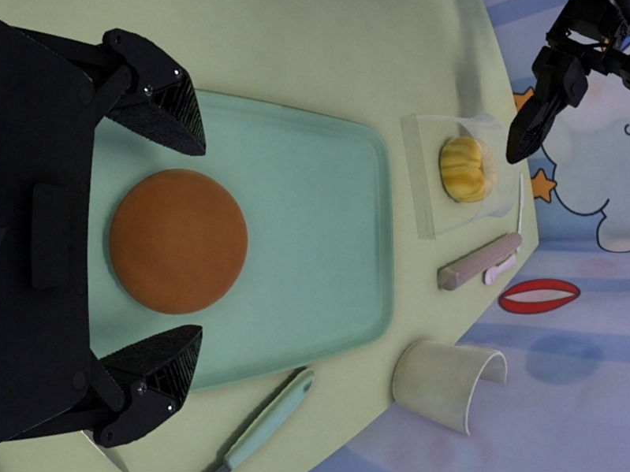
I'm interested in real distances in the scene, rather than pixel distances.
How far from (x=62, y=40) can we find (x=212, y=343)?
22.4 cm

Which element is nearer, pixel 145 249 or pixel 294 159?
pixel 145 249

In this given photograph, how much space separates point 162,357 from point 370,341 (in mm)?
243

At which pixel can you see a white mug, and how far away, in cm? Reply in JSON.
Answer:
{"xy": [437, 393], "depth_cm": 32.0}

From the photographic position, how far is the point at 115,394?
0.093m

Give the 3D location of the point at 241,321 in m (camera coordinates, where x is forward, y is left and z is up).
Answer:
(0.263, 0.057, -0.067)

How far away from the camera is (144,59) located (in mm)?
105

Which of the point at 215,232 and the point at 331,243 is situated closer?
the point at 215,232

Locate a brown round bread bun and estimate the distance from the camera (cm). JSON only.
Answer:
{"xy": [162, 257], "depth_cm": 18.0}

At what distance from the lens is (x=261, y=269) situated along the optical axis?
274mm

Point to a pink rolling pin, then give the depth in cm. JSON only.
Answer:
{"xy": [497, 251], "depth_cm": 48.0}

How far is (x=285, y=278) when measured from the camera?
28.8cm

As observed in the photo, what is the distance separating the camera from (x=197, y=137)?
159 mm

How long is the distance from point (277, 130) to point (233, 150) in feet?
0.147

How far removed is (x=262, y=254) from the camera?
0.903ft

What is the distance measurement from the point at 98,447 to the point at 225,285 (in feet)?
0.445

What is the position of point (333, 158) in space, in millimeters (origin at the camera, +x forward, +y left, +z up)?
(320, -18, 72)

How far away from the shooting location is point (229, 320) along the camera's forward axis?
0.257m

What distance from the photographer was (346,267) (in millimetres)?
328

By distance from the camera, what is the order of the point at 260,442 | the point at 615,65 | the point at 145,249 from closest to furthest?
the point at 145,249 → the point at 260,442 → the point at 615,65
